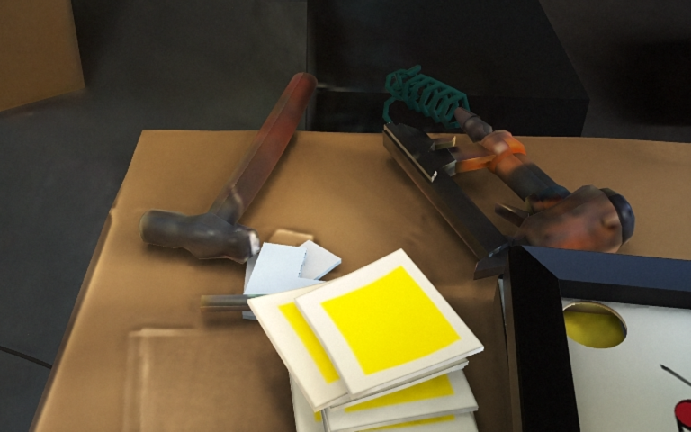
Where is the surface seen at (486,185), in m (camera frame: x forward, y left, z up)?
(0.832, -0.138, 0.030)

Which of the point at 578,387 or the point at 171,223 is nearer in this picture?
the point at 578,387

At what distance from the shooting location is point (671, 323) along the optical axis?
2.035 feet

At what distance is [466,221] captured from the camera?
0.740 m

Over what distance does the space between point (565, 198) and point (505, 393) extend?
210 mm

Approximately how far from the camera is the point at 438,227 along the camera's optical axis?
77.8 centimetres

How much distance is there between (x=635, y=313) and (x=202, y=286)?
1.124ft

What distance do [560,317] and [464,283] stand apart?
0.438 feet

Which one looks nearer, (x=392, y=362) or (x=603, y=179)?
(x=392, y=362)

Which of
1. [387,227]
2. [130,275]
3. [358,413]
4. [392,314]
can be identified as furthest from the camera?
[387,227]

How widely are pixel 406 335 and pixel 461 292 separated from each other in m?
0.145

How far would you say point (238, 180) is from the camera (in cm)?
77.9

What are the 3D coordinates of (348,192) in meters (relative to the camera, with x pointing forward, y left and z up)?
(0.817, -0.003, 0.023)

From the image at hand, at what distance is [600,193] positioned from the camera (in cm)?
72.2

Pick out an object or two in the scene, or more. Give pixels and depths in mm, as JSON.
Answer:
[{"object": "red handled hammer", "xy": [266, 151], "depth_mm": 821}]

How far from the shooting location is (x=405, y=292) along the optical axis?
0.610 m

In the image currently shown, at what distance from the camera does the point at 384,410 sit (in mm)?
556

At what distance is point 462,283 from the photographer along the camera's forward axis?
2.356 feet
